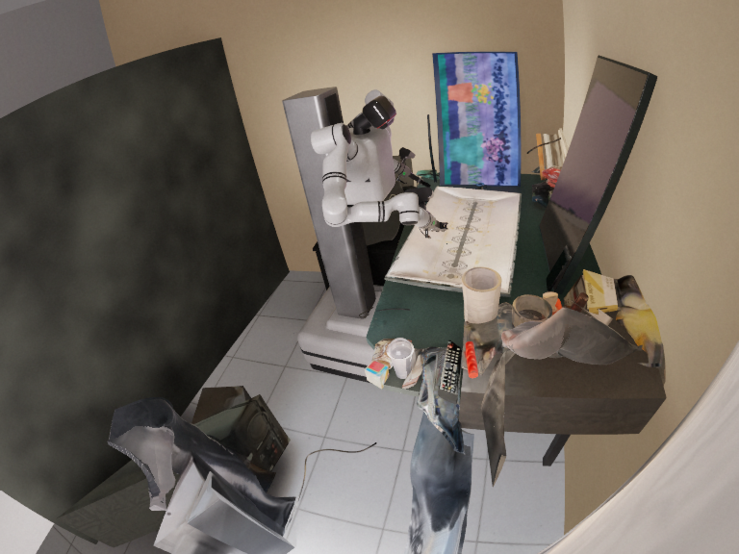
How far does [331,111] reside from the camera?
1.24 metres

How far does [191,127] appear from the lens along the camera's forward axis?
1740 millimetres

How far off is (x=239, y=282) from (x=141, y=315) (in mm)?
780

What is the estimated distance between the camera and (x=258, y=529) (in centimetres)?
101.0

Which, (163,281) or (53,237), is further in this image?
(163,281)

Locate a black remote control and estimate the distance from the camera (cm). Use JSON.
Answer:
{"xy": [450, 376], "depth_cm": 88.0}

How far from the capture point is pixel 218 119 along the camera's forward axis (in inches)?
75.50

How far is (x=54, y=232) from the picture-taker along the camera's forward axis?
110.6 cm

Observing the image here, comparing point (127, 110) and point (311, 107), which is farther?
point (127, 110)

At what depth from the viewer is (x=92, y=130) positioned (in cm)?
119.3

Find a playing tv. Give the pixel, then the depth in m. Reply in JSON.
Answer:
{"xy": [481, 126], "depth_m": 1.683}

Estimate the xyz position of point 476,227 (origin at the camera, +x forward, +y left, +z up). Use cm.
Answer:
(145.0, -43.9, 20.3)

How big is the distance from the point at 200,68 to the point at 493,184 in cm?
174.3

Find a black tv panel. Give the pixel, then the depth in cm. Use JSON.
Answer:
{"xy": [577, 203], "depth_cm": 104.4}

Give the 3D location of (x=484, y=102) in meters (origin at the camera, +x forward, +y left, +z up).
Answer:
(1.627, -0.573, 0.870)

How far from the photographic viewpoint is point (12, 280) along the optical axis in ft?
3.09

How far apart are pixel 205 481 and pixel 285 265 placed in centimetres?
203.6

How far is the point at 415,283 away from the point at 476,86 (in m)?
1.12

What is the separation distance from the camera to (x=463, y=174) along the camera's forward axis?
1814mm
